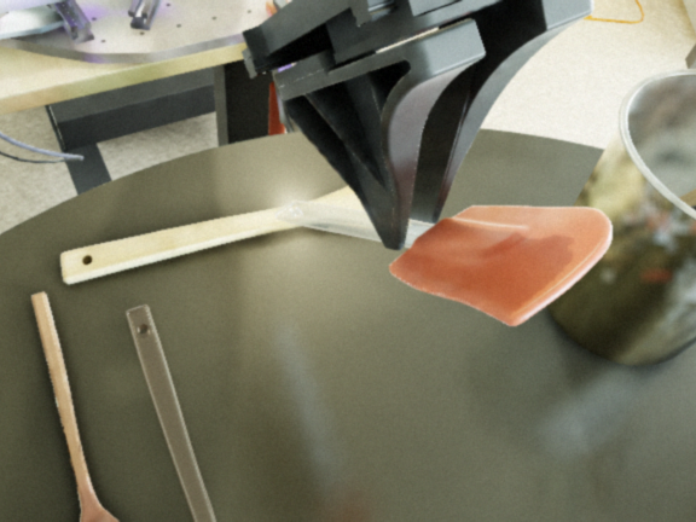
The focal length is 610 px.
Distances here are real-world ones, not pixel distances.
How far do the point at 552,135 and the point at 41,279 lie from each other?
5.164 feet

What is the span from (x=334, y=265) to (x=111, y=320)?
0.549 feet

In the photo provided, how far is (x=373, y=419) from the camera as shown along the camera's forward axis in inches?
15.98

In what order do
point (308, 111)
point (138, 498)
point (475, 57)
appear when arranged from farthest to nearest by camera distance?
point (138, 498)
point (308, 111)
point (475, 57)

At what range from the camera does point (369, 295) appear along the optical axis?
46.2 cm

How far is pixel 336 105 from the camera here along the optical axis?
22.6 cm

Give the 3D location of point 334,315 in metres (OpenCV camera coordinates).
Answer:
(-0.010, 0.040, 0.448)

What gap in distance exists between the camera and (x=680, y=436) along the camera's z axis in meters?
0.426

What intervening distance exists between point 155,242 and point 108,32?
29.7 centimetres

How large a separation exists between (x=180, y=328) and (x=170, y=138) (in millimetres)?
1245

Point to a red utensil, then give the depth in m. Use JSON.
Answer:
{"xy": [512, 239], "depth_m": 0.206}

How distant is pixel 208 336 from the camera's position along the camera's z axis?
1.397 ft

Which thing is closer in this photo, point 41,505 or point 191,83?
point 41,505

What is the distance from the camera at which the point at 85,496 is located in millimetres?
347

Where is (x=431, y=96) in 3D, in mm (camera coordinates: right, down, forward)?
(25, -49, 184)

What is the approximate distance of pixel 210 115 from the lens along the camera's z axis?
1.633 meters

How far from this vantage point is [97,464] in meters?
0.367

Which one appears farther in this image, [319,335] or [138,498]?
[319,335]
